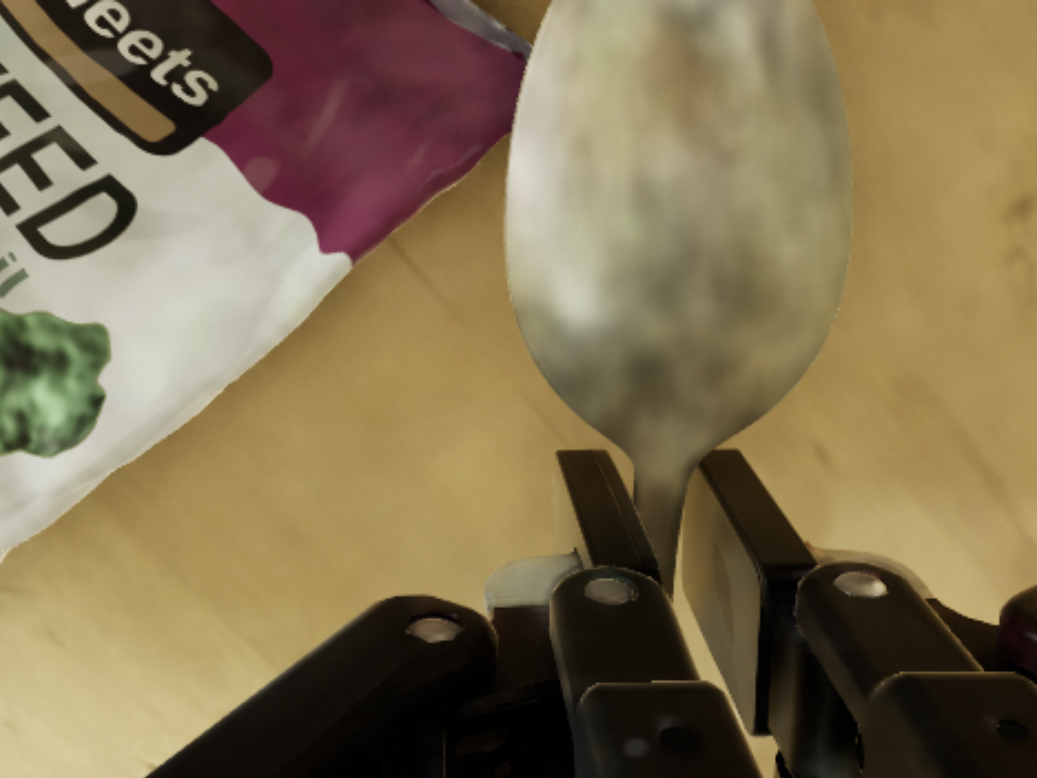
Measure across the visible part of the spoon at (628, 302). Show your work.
Actual size: about 3.9 cm
Edges: (512, 302), (839, 302)
Size in pixels = 839 - 512 = 327 px
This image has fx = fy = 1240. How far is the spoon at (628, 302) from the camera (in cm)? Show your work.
Depth = focal length * actual size / size in pixels = 1240 * 3.9 / 327 = 14.8 cm
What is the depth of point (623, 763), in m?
0.092
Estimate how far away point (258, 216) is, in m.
0.162
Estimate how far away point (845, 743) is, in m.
0.125
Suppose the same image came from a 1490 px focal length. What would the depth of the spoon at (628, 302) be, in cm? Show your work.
Depth = focal length * actual size / size in pixels = 1490 * 3.9 / 327 = 17.8 cm
